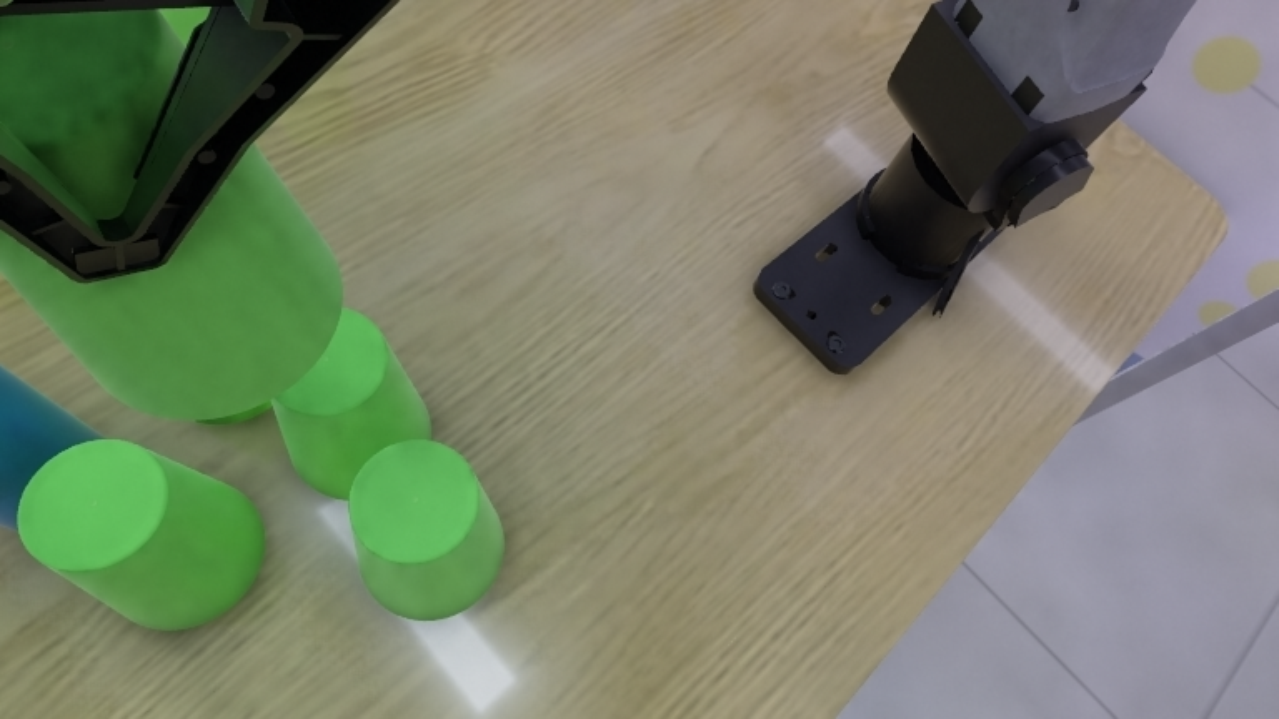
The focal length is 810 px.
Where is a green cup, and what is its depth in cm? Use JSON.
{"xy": [82, 521], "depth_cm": 25.3}
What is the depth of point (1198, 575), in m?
1.228
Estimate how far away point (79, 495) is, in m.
0.256
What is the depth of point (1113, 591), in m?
1.194
